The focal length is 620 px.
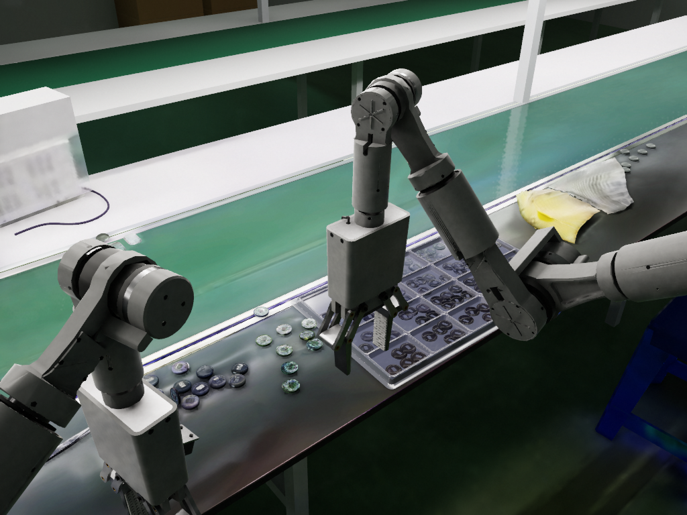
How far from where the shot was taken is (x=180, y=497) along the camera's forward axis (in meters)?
0.57

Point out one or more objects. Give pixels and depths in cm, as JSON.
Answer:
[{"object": "yellow crumpled sheet", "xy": [557, 213], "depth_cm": 143.2}, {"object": "blue stool", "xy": [667, 345], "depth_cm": 173.1}, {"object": "whitish rumpled sheet", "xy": [602, 178], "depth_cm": 160.9}]

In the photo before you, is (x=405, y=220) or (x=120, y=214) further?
(x=120, y=214)

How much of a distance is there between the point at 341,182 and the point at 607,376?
1.25 metres

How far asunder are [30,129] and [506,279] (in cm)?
116.1

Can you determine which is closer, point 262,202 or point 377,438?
point 262,202

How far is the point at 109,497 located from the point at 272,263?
591 mm

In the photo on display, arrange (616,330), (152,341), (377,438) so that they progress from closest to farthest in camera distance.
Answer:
(152,341) → (377,438) → (616,330)

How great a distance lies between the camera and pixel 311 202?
5.062ft

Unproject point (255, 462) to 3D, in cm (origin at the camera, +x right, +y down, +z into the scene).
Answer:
(-12.4, 28.9, 87.8)

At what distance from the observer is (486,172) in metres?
1.70

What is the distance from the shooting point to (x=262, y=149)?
181.2 centimetres

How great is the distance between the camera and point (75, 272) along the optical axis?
17.37 inches

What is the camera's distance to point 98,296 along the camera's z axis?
0.42 m

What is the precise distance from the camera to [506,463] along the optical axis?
1880 millimetres

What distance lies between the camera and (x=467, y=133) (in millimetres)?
1937

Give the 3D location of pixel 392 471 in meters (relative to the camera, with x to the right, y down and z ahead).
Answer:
(0.146, 0.636, 1.849)

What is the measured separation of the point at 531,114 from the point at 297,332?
135.4 cm
